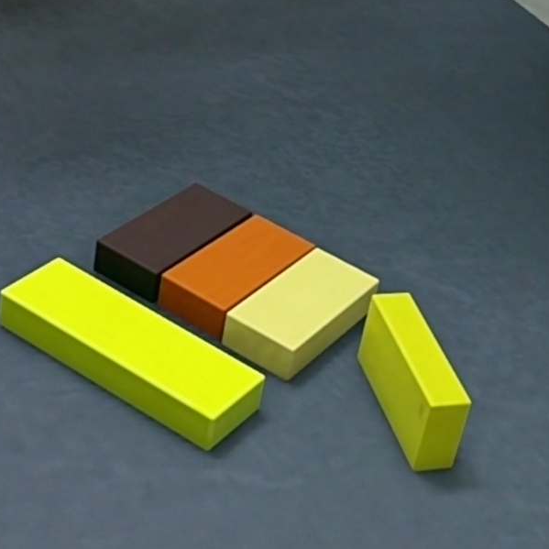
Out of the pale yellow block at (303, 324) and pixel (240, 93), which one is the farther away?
Pixel (240, 93) is farther.
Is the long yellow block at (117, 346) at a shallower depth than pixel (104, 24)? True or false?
True.
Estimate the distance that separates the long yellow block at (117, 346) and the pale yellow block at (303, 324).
Best guess: 2.6 in.
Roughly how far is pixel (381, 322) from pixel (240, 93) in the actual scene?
~8.0 in
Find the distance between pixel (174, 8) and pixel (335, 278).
~9.9 in
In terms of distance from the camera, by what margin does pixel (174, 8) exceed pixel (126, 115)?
Estimated 3.8 in.
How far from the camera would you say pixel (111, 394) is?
17.9 in or so.
